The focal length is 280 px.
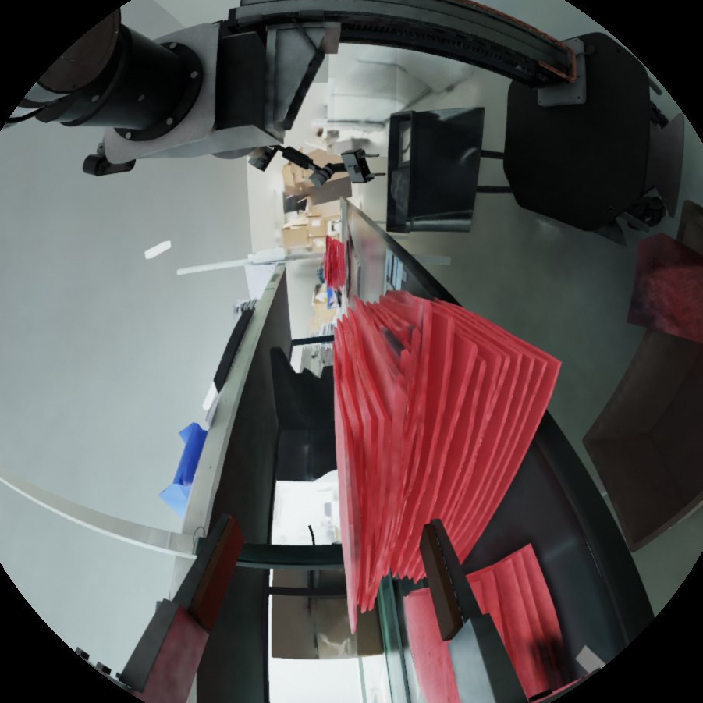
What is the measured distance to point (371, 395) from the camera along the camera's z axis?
12.2 centimetres

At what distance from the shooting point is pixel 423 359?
0.492 ft

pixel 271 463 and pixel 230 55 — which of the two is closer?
pixel 230 55

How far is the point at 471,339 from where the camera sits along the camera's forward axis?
0.574ft

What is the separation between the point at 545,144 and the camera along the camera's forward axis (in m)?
0.470

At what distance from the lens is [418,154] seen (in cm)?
71.2

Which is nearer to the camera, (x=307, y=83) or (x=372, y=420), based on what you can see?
(x=372, y=420)

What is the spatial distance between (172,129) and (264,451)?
111.0cm

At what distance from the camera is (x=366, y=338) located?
19.6 centimetres

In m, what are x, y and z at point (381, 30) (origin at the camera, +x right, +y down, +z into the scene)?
(0.061, -0.619, 0.285)

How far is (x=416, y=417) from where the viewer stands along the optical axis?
16.3 centimetres

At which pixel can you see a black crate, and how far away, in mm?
(452, 199), 788 mm

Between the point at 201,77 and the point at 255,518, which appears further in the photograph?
the point at 255,518

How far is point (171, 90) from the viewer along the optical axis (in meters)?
0.177

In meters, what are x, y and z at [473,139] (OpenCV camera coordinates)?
(0.391, -0.674, 0.661)

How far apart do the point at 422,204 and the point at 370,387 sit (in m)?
0.857

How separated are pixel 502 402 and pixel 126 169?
2.700 feet

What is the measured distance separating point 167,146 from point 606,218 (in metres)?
0.780
